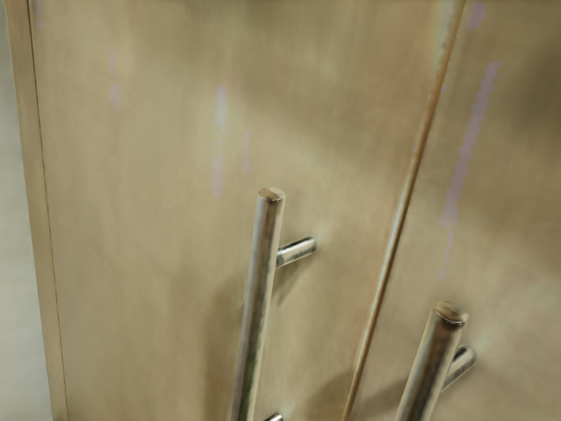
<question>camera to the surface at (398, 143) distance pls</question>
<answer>214 millimetres</answer>
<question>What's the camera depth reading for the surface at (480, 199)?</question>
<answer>193 millimetres</answer>
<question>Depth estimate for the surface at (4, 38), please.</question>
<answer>531 millimetres</answer>
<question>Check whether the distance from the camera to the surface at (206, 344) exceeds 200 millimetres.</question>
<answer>yes</answer>
